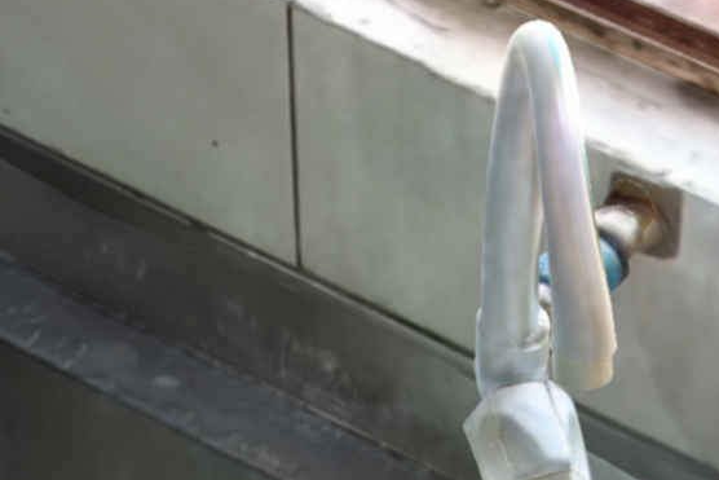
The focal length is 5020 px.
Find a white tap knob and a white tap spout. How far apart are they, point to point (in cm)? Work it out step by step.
White tap knob: at (555, 475), depth ≈ 187.2 cm
White tap spout: at (552, 161), depth ≈ 170.7 cm
Gap across the image ≈ 11.4 cm
Depth gap = 187.2 - 170.7 = 16.5 cm
Distance = sqrt(gap across the image^2 + depth gap^2) = sqrt(11.4^2 + 16.5^2) = 20.1 cm
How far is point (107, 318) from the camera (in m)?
2.231
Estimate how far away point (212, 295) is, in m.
2.184
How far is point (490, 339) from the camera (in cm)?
189.9
